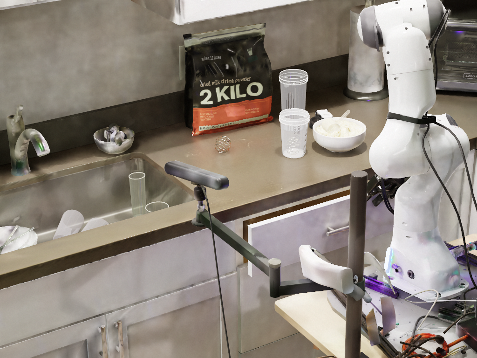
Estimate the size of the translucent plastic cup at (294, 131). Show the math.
Real span: about 15.4 cm
Opposite edges: (294, 108), (294, 158)
Span in pixels = 158 - 108 = 50 px
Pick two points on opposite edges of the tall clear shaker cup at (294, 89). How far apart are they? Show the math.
Real span: about 7.9 cm
Opposite edges: (280, 90), (305, 89)
Span in pixels = sqrt((305 - 280)^2 + (90 - 89)^2) = 25 px
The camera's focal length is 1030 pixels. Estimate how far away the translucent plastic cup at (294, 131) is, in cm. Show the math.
Distance from the camera = focal length * real span / span in pixels = 1030 * 15.4 / 50 = 317.2 cm
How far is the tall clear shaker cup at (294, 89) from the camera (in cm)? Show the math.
Distance from the camera = focal length * real span / span in pixels = 1030 * 7.9 / 25 = 325.5 cm
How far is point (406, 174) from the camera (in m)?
2.463
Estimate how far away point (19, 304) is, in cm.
261.2
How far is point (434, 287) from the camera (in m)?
2.519
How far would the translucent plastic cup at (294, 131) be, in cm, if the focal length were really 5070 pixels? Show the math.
Distance from the camera = focal length * real span / span in pixels = 5070 * 15.4 / 50 = 1561.6 cm
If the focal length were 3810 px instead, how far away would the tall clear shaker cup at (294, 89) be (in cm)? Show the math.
Distance from the camera = focal length * real span / span in pixels = 3810 * 7.9 / 25 = 1204.0 cm
